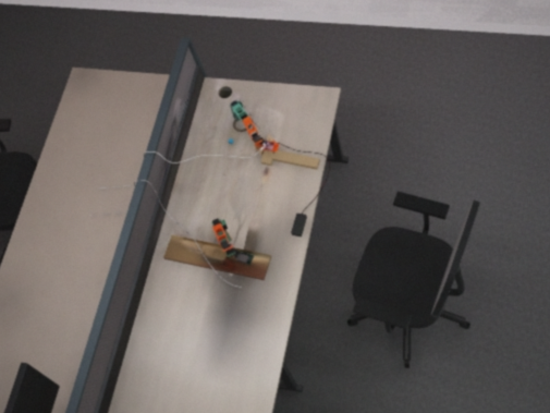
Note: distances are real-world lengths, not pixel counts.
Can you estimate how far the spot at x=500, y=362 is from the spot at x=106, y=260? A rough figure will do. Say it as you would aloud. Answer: Two hundred seven centimetres.
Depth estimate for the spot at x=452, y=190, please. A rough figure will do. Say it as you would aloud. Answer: Five hundred seven centimetres.
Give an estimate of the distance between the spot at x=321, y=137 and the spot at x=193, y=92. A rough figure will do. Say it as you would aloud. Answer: Seventy-three centimetres.
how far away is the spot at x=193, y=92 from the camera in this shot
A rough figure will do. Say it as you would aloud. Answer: Four hundred sixty-eight centimetres.
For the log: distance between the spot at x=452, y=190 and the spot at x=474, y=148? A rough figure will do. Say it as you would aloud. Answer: Thirty centimetres.
